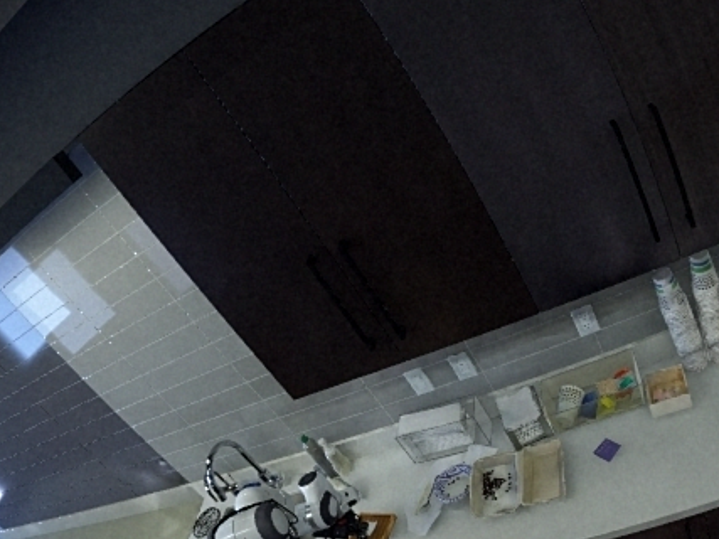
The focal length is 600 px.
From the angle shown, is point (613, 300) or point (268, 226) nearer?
point (268, 226)

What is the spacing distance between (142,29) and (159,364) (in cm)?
139.0

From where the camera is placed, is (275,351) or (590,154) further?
(275,351)

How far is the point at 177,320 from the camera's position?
206.7 centimetres

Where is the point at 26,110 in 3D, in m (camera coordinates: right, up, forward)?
(-0.825, 0.420, 1.316)

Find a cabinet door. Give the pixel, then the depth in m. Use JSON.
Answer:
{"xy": [241, 258], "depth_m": 1.460}

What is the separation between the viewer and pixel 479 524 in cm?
172.5

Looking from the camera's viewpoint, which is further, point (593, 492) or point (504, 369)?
point (504, 369)

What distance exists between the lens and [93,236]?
1.916 m

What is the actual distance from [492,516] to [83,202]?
1.659 meters

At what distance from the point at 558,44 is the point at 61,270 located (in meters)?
1.800

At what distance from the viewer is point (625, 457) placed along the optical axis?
1.621 metres

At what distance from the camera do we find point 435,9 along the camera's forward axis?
3.551 ft

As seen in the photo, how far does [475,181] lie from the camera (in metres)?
1.262

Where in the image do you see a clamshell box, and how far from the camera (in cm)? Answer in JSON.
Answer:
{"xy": [544, 469], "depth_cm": 175.7}

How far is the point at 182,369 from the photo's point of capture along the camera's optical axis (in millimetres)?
2199

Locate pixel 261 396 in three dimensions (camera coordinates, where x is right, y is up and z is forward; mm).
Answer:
(-369, -479, 2213)

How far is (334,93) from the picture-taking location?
1.205 m

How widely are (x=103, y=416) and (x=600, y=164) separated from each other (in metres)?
2.246
